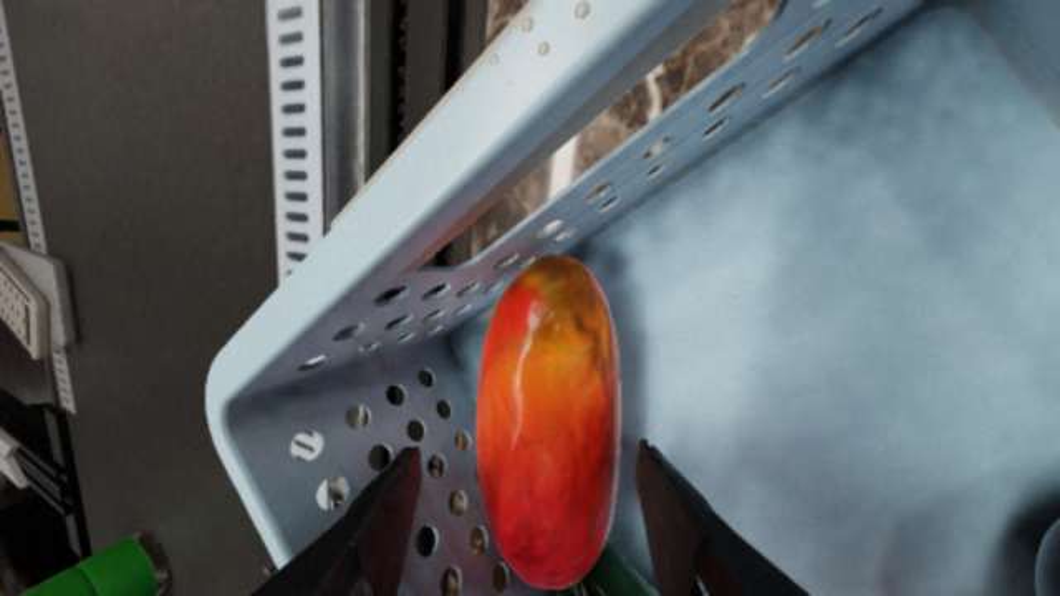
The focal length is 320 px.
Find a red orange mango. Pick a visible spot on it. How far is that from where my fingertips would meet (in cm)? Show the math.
Where the fingertips would meet: pixel (523, 460), depth: about 9.4 cm
Red orange mango: pixel (540, 437), depth: about 8.7 cm
Forward = object depth - fingertip depth = 8.7 - 9.4 = -0.7 cm
Right of the fingertips: about 0.5 cm
Down from the fingertips: about -1.0 cm
Straight-line distance = sqrt(forward^2 + right^2 + down^2) = sqrt((-0.7)^2 + 0.5^2 + (-1.0)^2) = 1.3 cm
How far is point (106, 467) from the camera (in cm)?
33.1
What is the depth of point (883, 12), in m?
0.07
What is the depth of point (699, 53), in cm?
10.4
